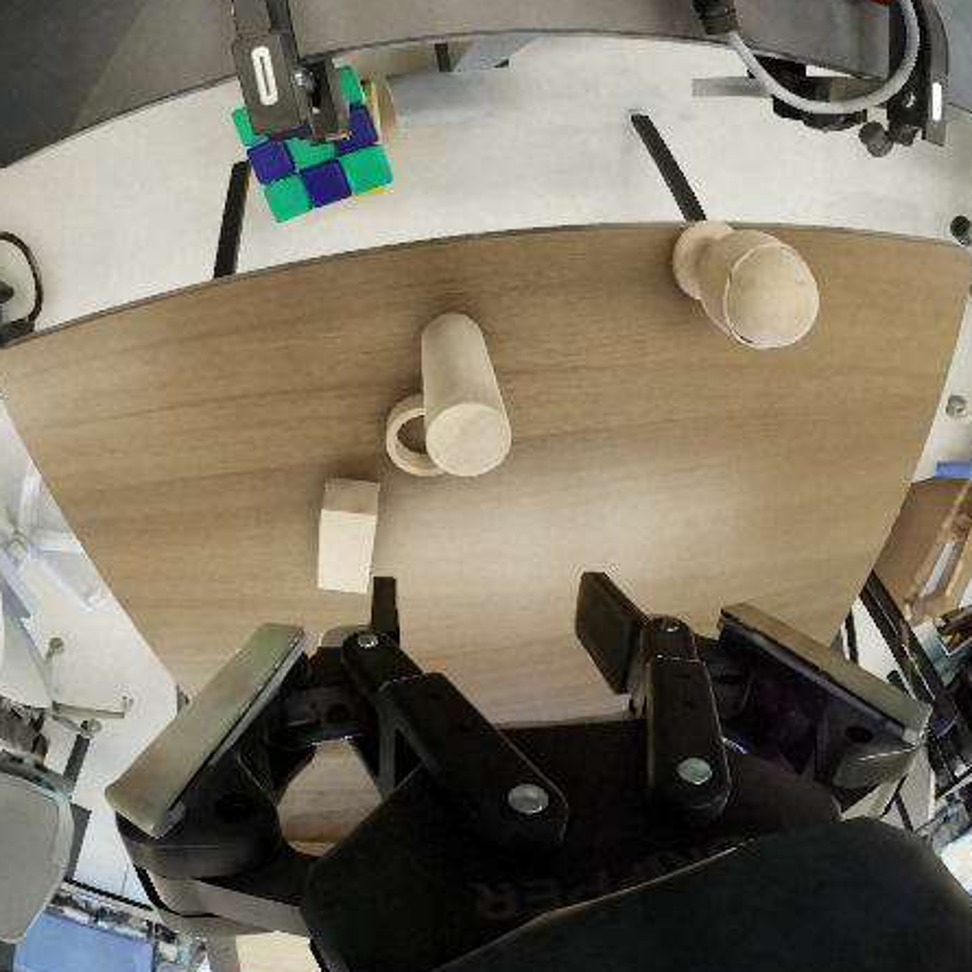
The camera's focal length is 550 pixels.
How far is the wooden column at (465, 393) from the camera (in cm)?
19.8
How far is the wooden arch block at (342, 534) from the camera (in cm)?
29.5
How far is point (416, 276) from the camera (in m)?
0.241
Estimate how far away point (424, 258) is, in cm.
23.6
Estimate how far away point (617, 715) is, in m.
0.091
